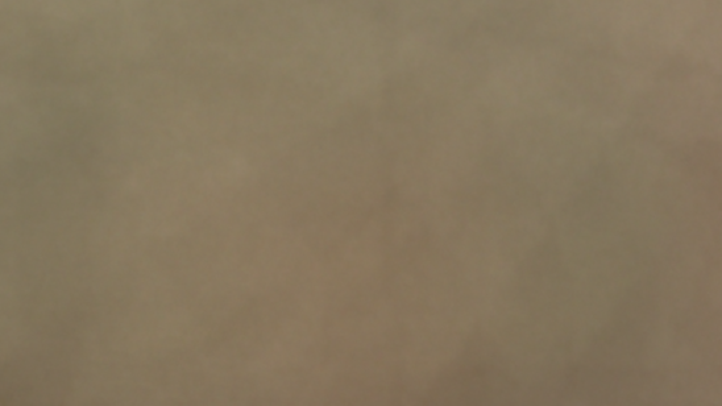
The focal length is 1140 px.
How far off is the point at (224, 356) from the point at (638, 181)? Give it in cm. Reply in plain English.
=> Between the point at (638, 181) and the point at (224, 356), the distance is 20.4 cm.
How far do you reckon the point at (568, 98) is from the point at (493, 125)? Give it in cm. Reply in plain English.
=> From the point at (568, 98) to the point at (493, 125) it is 4.1 cm.
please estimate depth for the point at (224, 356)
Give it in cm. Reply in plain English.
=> The camera depth at the point at (224, 356) is 39.5 cm.
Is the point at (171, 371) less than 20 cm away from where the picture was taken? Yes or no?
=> No.
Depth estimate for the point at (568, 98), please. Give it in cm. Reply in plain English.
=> Relative to the camera, the point at (568, 98) sits at a depth of 48.1 cm.
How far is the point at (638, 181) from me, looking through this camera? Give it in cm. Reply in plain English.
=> From the lens, the point at (638, 181) is about 49.4 cm away.
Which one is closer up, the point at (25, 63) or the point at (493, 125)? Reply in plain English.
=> Between the point at (493, 125) and the point at (25, 63), the nearer to the camera turns out to be the point at (25, 63).
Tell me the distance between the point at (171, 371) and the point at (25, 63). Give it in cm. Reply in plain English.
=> The segment joining the point at (171, 371) and the point at (25, 63) has a length of 11.4 cm.
